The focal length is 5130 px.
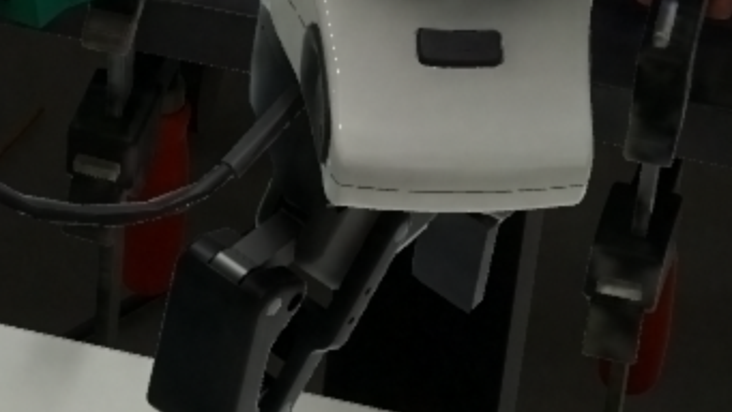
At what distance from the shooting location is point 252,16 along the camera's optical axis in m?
1.706

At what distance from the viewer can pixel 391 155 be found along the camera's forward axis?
1203 millimetres

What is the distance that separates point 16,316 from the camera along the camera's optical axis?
2.681 meters

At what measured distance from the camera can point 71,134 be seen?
67.77 inches

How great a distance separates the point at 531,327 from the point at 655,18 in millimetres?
1047

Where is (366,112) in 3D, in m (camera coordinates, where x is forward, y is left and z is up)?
(1.206, 0.000, 0.022)

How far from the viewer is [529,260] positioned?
6.479ft

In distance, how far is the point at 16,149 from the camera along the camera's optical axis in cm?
277.3

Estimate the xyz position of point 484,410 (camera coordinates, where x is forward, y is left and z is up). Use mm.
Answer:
(1982, -46, -79)

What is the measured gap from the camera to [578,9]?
1.226m

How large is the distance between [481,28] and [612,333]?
507 mm

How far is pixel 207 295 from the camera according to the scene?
1291mm

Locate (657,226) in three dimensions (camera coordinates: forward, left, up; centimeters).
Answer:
(171.2, -9.7, -0.7)

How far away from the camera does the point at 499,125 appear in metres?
1.210
